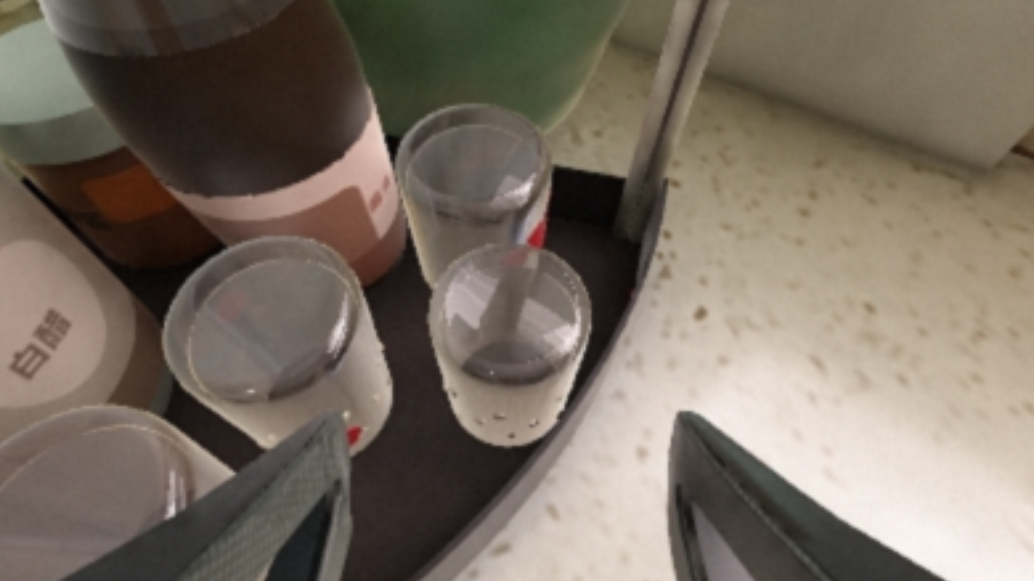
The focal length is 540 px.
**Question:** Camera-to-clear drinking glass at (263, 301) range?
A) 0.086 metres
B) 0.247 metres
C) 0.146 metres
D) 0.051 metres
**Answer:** C)

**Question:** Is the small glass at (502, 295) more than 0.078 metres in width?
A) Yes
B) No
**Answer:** B)

